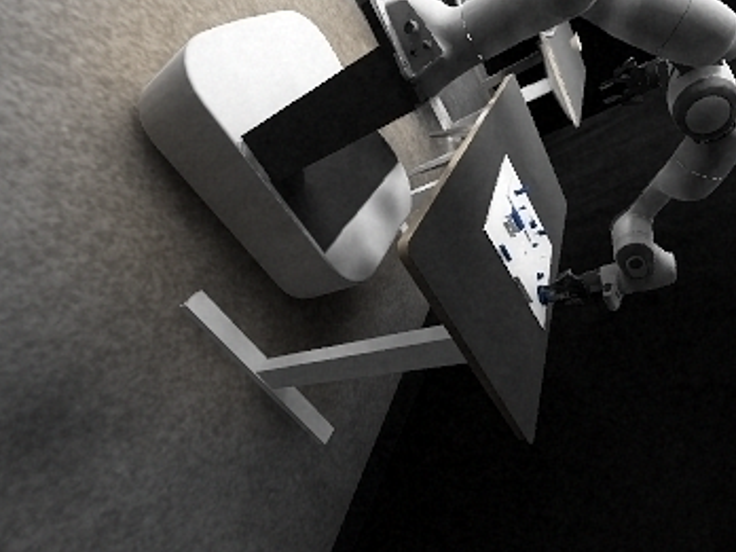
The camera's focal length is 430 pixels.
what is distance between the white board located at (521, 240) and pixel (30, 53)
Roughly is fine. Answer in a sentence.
The distance separating the white board located at (521, 240) and pixel (30, 53) is roughly 130 cm.

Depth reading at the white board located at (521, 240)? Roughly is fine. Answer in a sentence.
The white board located at (521, 240) is at a depth of 120 cm.

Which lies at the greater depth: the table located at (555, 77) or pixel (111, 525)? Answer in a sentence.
Of the table located at (555, 77) and pixel (111, 525), the more distant from the viewpoint is the table located at (555, 77).

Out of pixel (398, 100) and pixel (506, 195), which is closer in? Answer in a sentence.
Comparing pixel (398, 100) with pixel (506, 195), the nearer to the camera is pixel (398, 100).

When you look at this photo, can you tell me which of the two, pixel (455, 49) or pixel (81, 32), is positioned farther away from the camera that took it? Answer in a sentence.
Depth comparison of pixel (455, 49) and pixel (81, 32): the farther is pixel (81, 32).

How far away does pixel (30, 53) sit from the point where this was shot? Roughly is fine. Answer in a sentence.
The z-distance from the camera to pixel (30, 53) is 117 cm.

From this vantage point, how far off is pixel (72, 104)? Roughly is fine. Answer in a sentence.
The distance between the lens and pixel (72, 104) is 121 cm.

